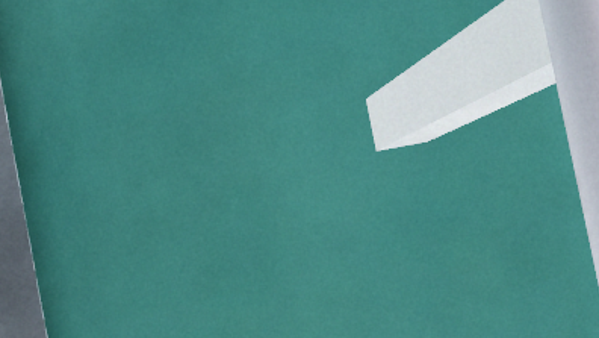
Depth estimate for the point at (3, 97), please. I need it in mm. Tell me briefly. The point at (3, 97) sits 990 mm from the camera.
In the actual world, the point at (2, 137) is how far from the point at (23, 246) (mm)? Use a full sentence. Measured in 3D, the distance from the point at (2, 137) to the point at (23, 246) is 87 mm.
What's the camera depth reading for the point at (11, 208) (mm)? Use a full sentence. The estimated depth of the point at (11, 208) from the camera is 958 mm.
What's the distance to the point at (23, 246) from the camera position (mm)? Use a full sentence. The point at (23, 246) lies at roughly 957 mm from the camera.
What distance is the point at (2, 137) from the camera at (mm)? Use a full sentence. The range from the camera to the point at (2, 137) is 963 mm.
Distance from the point at (11, 208) to the point at (3, 97) (mm)? Use a full sentence. A straight line from the point at (3, 97) to the point at (11, 208) would be 94 mm long.
